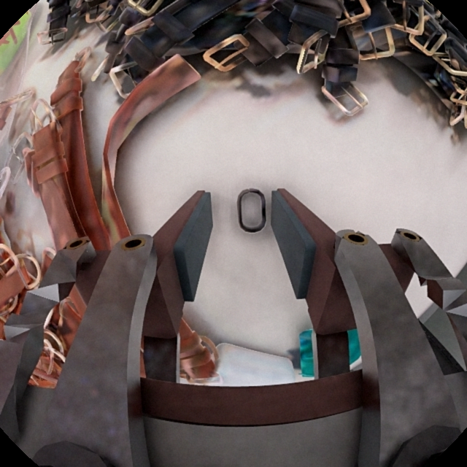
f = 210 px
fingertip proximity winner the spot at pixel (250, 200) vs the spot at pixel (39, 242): the spot at pixel (250, 200)
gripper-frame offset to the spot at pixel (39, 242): 18.4 centimetres to the left, 3.0 centimetres down, 1.2 centimetres forward
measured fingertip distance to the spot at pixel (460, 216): 21.4 centimetres
